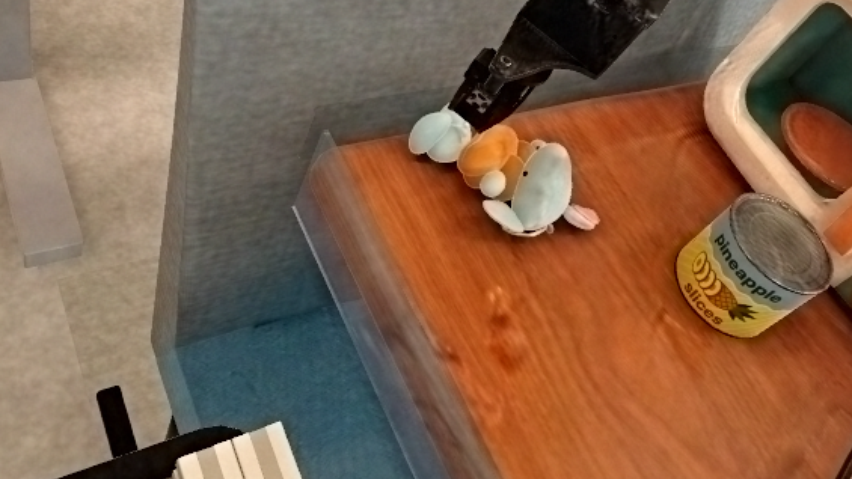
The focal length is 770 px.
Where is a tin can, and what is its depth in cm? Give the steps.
Pixel: (729, 262)
Edge pixels: (699, 317), (808, 220)
Apparent size = sqrt((808 - 699)^2 + (317 - 220)^2) = 146 px
True size: about 8.4 cm
Depth = focal length * true size / apparent size = 770 * 8.4 / 146 = 44.3 cm
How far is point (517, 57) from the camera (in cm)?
32.8
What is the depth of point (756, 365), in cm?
42.8
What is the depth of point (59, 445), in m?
0.866
